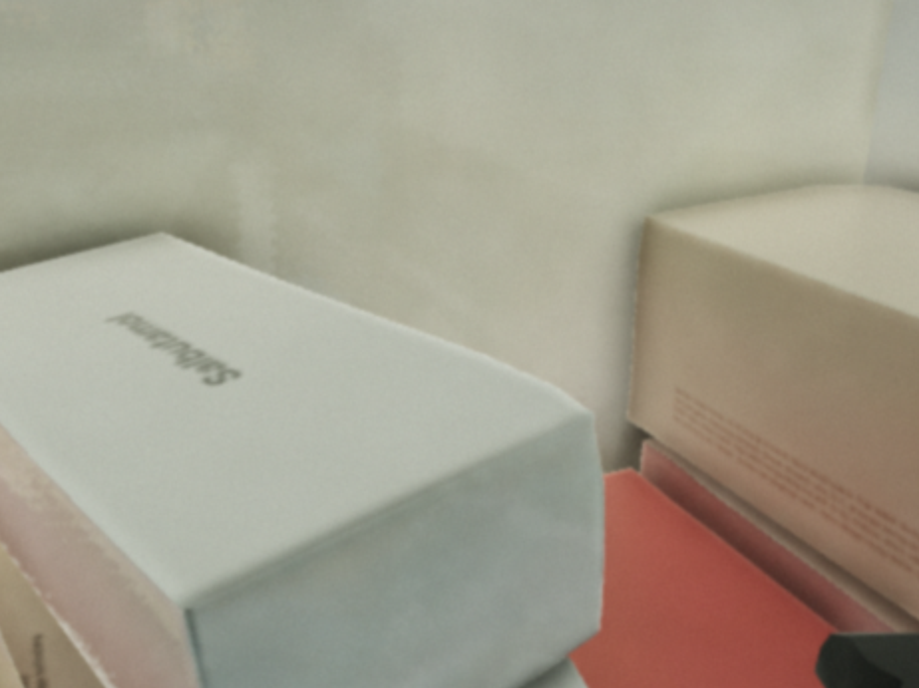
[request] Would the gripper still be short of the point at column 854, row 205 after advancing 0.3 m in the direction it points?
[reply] No.
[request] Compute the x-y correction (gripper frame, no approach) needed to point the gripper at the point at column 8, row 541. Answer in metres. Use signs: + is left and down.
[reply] (+0.059, +0.025)
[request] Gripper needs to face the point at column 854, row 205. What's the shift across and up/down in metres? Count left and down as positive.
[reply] (-0.121, -0.006)
